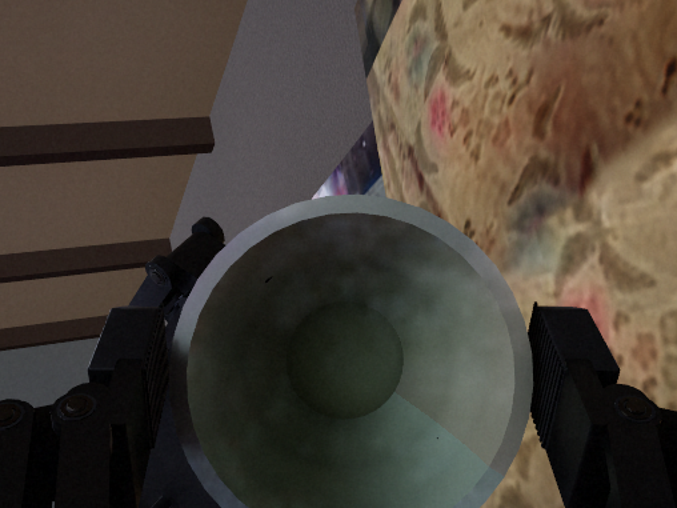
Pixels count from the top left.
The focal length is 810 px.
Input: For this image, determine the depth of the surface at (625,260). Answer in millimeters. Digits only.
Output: 503
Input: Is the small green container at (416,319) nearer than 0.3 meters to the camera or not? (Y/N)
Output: Y
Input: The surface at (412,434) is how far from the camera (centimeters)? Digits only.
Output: 15.7
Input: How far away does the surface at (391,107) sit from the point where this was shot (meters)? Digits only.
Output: 0.863
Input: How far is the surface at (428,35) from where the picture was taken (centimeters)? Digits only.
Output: 75.0
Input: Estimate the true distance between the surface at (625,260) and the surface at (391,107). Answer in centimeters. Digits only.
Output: 41.1
